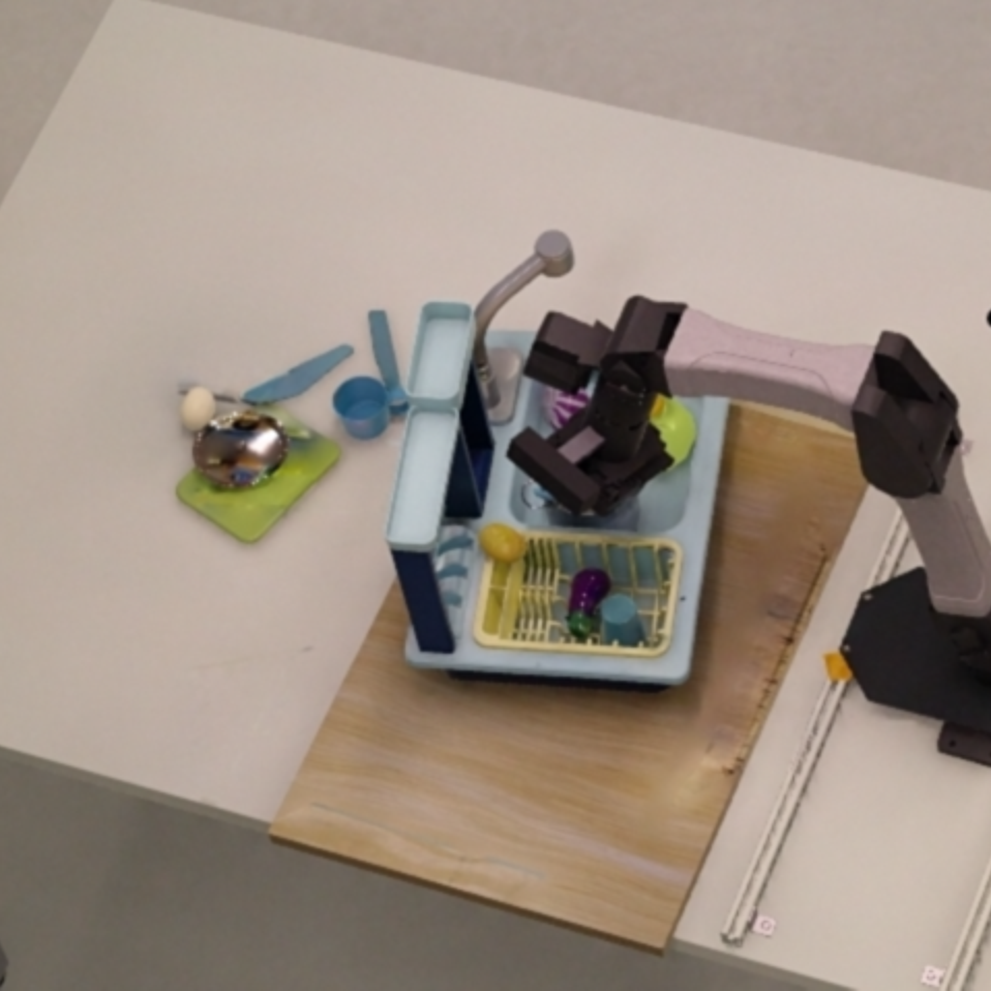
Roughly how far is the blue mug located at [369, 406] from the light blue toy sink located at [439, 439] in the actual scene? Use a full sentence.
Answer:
Measured in 3D, the distance from the blue mug located at [369, 406] to the light blue toy sink located at [439, 439] is 0.4 m.
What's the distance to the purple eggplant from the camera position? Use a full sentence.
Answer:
Along the camera's viewing axis, the purple eggplant is 3.9 m out.
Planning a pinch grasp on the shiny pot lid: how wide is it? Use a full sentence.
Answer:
The real-world width of the shiny pot lid is close to 0.1 m.
